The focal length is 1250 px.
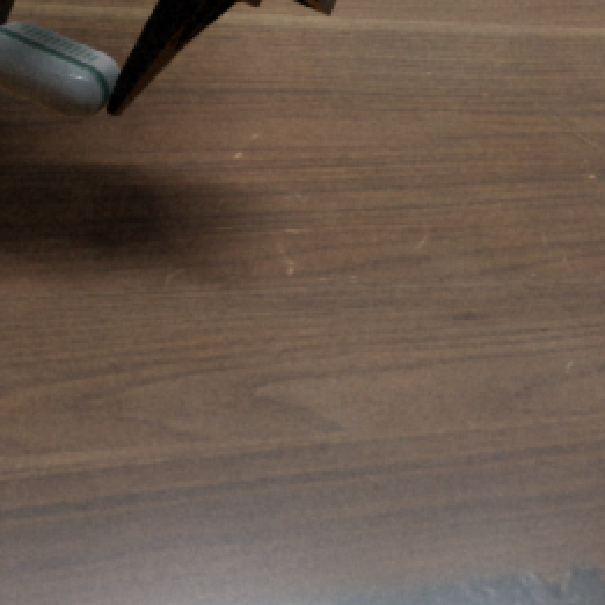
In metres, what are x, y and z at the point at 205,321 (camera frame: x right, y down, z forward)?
(-0.041, 0.008, 0.527)

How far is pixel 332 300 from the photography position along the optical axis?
0.558 m

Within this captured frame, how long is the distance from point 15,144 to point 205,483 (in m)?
0.194

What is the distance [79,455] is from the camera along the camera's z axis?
1.520 feet

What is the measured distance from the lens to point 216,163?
0.598 m

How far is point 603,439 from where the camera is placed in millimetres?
550

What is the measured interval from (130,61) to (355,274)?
145 mm

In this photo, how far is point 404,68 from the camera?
69.6 cm

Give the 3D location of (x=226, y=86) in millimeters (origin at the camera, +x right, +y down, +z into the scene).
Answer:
(-40, -111, 640)

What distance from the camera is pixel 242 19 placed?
68.4 centimetres

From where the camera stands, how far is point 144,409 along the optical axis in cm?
48.7

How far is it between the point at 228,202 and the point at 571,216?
7.18 inches

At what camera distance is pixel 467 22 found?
0.747 m

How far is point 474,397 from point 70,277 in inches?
7.05
